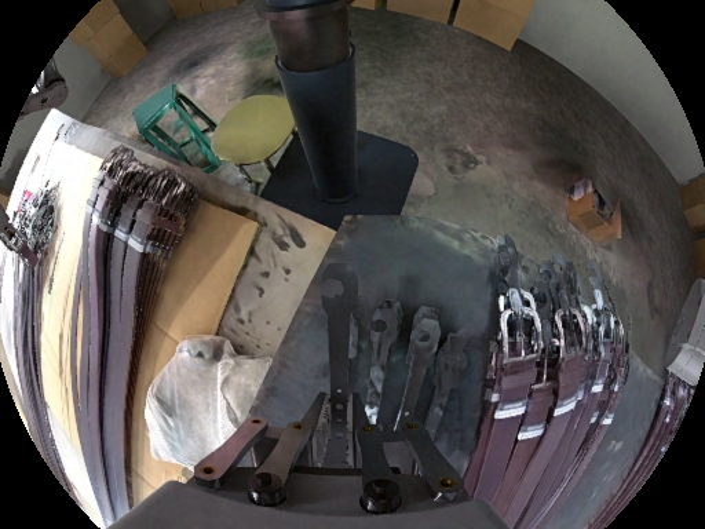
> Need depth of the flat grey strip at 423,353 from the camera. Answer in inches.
8.8 inches
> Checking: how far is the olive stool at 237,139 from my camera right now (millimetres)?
823 millimetres
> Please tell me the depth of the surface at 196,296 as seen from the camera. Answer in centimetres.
30.5 centimetres
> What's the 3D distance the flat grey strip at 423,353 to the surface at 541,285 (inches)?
5.8 inches
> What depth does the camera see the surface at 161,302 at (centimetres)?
30.4 centimetres
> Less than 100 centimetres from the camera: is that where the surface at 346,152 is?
yes
